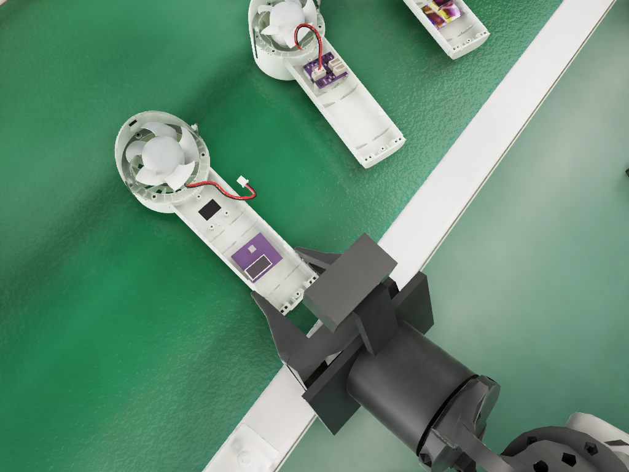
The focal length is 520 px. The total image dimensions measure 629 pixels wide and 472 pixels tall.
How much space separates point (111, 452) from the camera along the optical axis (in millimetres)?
359

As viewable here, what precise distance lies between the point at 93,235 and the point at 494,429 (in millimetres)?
338

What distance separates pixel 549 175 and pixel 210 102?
30.1 centimetres

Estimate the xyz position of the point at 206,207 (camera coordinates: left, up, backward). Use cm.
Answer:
(8.1, 2.1, -38.9)

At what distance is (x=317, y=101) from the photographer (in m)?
0.42

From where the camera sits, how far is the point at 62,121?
43.8 cm

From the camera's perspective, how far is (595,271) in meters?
0.42

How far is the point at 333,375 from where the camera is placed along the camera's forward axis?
0.29 m

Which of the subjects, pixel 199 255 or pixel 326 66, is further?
pixel 326 66

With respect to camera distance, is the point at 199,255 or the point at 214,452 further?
the point at 199,255

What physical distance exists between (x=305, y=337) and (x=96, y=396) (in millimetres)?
171

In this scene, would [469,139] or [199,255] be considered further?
[469,139]

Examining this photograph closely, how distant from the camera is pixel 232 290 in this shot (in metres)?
0.40

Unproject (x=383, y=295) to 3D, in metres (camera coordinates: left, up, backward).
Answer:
(-0.033, -0.029, -0.250)

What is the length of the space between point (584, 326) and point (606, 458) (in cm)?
18.9

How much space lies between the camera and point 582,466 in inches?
9.11

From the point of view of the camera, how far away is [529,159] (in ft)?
1.49

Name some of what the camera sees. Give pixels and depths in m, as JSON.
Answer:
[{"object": "purple circuit board", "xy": [258, 252], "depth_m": 0.381}]
